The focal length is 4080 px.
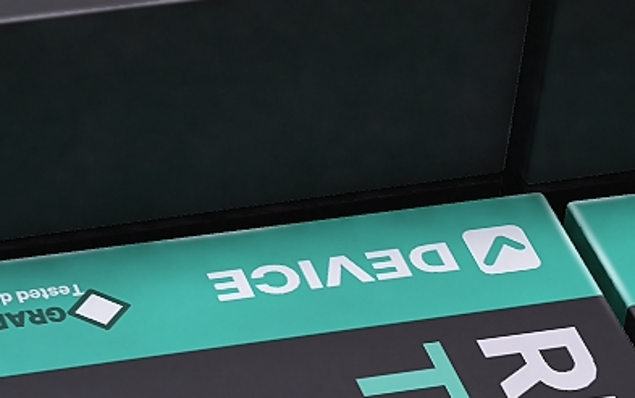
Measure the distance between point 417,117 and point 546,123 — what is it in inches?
0.79

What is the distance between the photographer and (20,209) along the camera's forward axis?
594 mm

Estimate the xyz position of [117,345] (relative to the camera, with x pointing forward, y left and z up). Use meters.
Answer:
(0.582, 0.029, -0.021)

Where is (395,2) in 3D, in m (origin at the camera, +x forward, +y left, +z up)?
(0.594, -0.011, 0.029)

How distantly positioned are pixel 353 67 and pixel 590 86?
0.038 metres

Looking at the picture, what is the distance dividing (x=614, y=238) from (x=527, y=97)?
2.5 cm

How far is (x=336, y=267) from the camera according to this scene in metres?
0.602

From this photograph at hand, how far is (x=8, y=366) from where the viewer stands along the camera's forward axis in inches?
22.69

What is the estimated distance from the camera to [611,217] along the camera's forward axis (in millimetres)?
618

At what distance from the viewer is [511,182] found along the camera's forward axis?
62.6 centimetres

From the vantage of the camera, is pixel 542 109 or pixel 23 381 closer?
pixel 23 381

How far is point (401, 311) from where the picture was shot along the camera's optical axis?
59.5 centimetres

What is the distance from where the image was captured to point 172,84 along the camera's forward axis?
590 millimetres

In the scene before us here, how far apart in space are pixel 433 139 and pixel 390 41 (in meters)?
0.022

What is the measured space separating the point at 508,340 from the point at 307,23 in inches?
2.14

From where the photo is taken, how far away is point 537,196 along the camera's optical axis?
620 millimetres

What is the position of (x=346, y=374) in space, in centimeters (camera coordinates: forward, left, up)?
(58.2, -0.4, -2.5)

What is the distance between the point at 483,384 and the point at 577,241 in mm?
42

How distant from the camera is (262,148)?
0.603m
